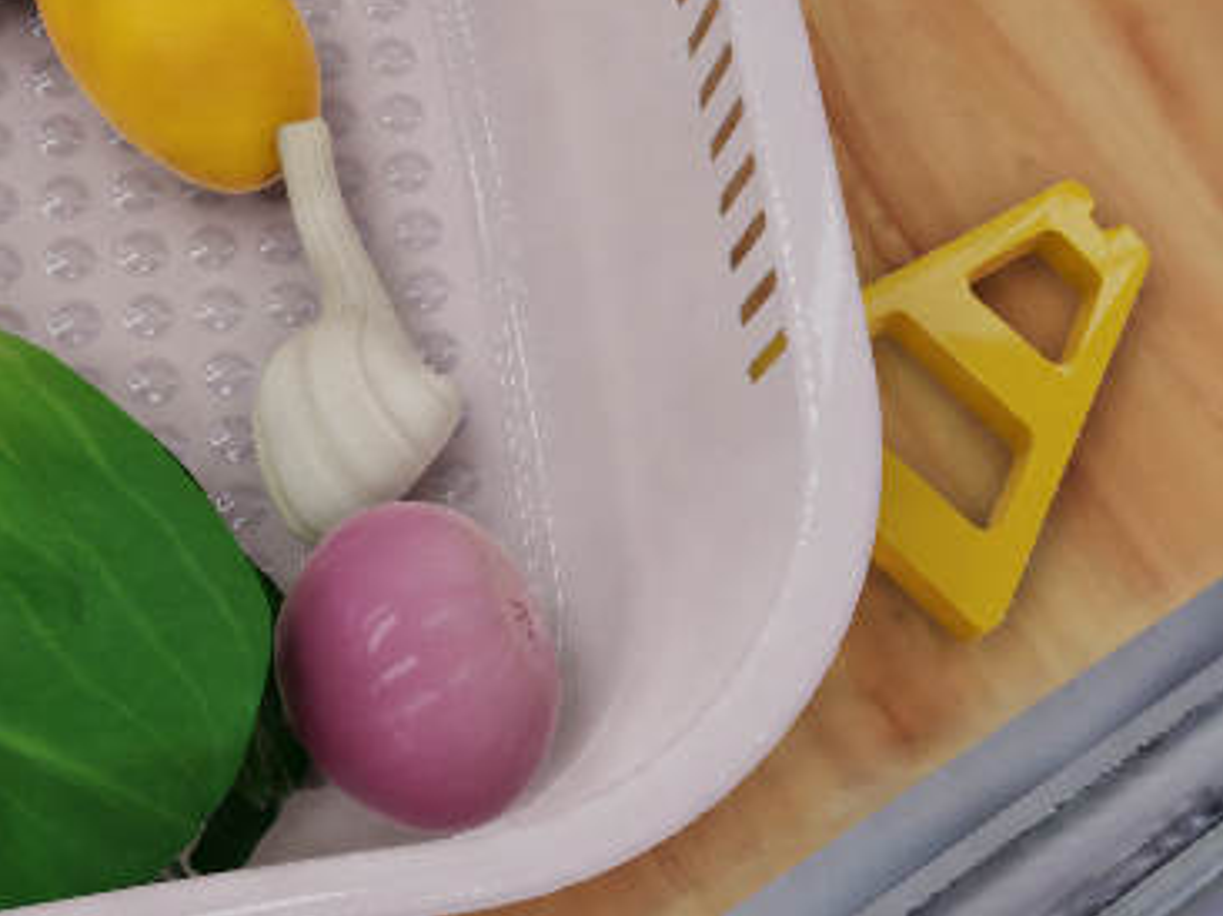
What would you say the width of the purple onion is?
72 mm

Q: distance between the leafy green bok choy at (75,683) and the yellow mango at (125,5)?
176 mm

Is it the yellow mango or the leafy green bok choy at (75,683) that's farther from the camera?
the yellow mango

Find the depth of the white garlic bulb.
462 mm

